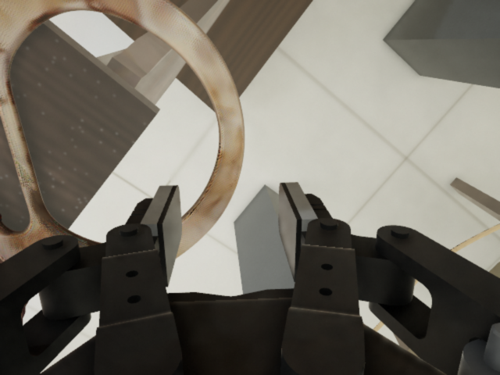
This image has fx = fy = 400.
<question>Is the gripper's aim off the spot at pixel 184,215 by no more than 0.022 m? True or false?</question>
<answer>false</answer>
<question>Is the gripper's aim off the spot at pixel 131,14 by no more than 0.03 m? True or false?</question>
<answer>false</answer>
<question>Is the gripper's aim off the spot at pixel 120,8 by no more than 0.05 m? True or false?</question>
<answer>false</answer>
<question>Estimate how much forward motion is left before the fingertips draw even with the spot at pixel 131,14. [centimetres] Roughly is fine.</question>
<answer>5 cm</answer>
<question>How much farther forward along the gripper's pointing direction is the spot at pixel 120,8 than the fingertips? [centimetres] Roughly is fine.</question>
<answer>5 cm</answer>
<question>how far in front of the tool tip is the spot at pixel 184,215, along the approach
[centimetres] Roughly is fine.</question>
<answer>6 cm</answer>
